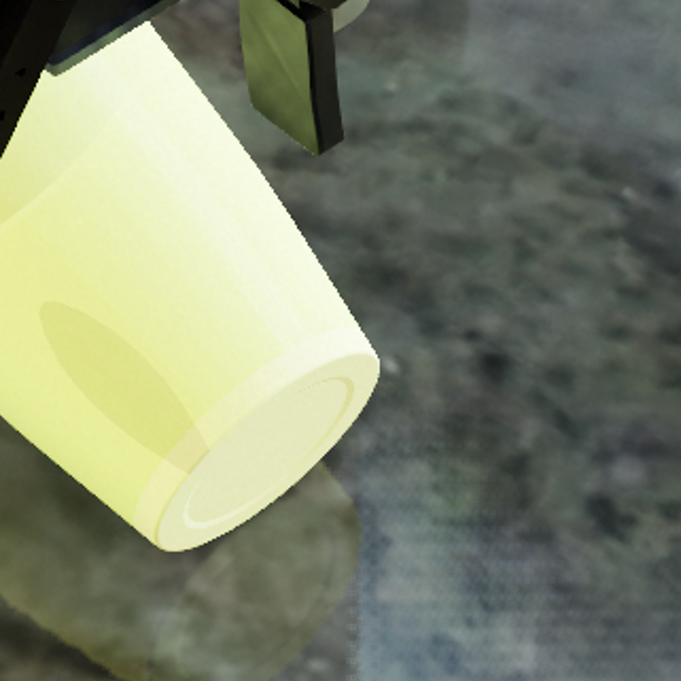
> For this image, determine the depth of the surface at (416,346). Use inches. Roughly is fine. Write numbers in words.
Forty-one inches
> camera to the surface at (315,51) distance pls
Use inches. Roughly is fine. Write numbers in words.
Forty inches
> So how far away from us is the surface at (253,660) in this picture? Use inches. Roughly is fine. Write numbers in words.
Forty inches
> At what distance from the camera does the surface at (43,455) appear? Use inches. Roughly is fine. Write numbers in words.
Forty-one inches
